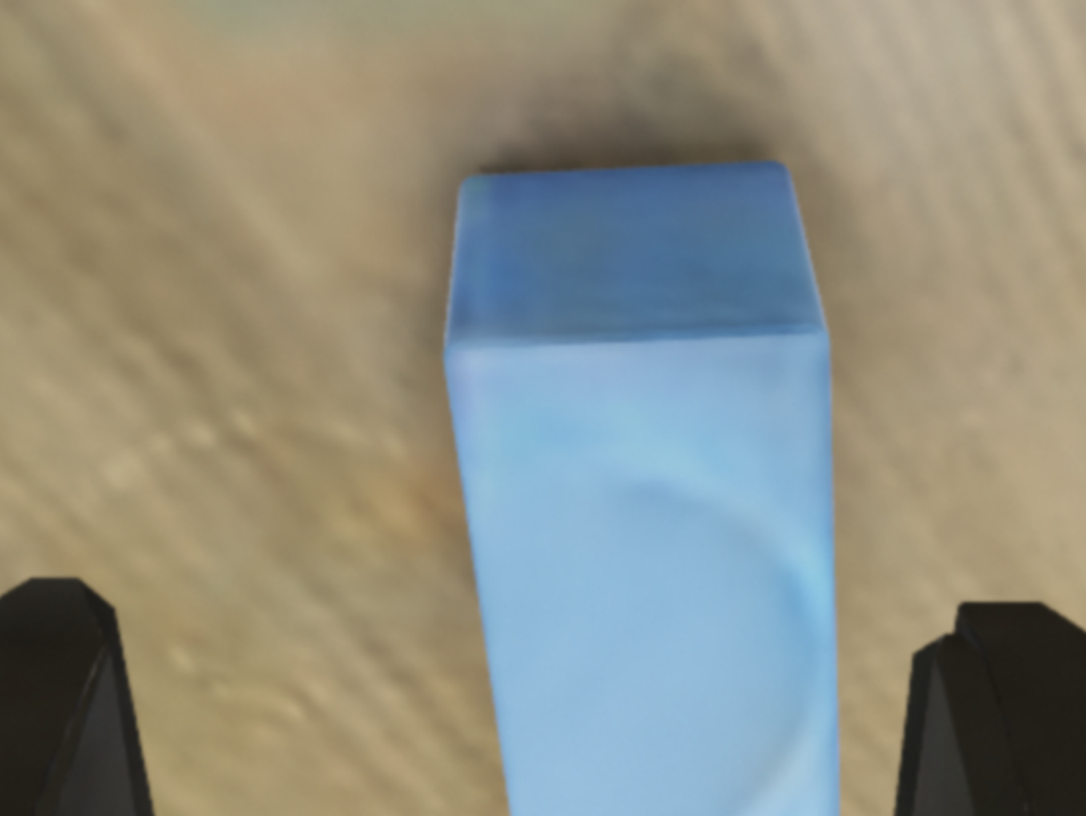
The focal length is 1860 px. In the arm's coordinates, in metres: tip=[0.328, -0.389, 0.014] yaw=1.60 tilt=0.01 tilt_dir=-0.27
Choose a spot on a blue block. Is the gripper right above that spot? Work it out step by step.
Blue block: at (629, 581)
Where the gripper would land: (529, 491)
Offset right in the picture: about 0.008 m
Offset up in the picture: about -0.009 m
Picture right, in the arm's axes = (cos(yaw), sin(yaw)) = (cos(1.60), sin(1.60)) = (-0.029, 1.000)
Picture up, in the arm's axes = (-sin(yaw), cos(yaw)) = (-1.000, -0.029)
Move = offset right * picture right + offset up * picture up = 0.008 * (-0.029, 1.000) + (-0.009) * (-1.000, -0.029) = (0.009, 0.008) m
Goal = tip + move = (0.328, -0.389) + (0.009, 0.008) = (0.337, -0.381) m
Length of the move = sqrt(0.009^2 + 0.008^2) = 0.012 m
Lined up (within 0.02 m)? 0.012 < 0.02, so yes
